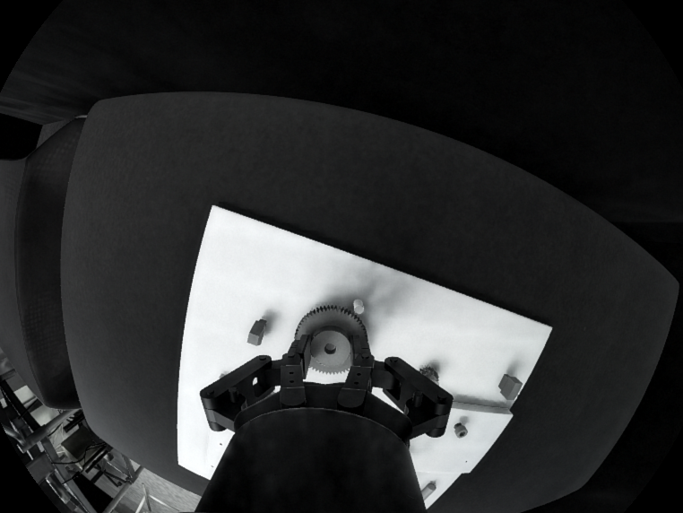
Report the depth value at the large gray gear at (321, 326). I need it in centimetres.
Roughly 21.0 centimetres
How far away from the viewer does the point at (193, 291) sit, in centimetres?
Roughly 22.4 centimetres
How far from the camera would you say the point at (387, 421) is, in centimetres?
Roughly 10.0 centimetres
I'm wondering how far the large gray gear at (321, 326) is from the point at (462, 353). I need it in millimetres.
Roughly 142 millimetres
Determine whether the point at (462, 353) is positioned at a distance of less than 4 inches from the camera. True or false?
False
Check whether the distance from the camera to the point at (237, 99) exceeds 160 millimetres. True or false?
True
